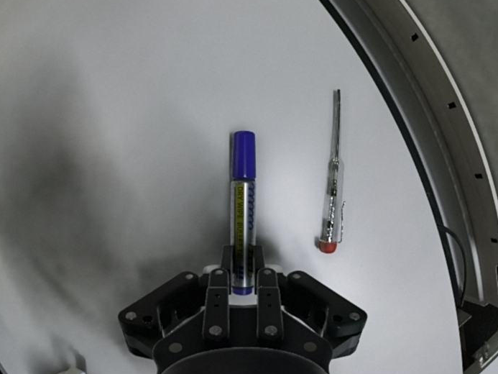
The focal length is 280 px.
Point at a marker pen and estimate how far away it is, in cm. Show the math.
Pixel: (240, 252)
Endpoints: (242, 295), (243, 177)
Size in pixels = sqrt((243 - 242)**2 + (295 - 177)**2) = 118 px
Actual size ~ 9.2 cm
Distance = focal length * actual size / size in pixels = 280 * 9.2 / 118 = 21.8 cm
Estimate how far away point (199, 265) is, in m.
0.228
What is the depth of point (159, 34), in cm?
21.5
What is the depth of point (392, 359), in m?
0.235
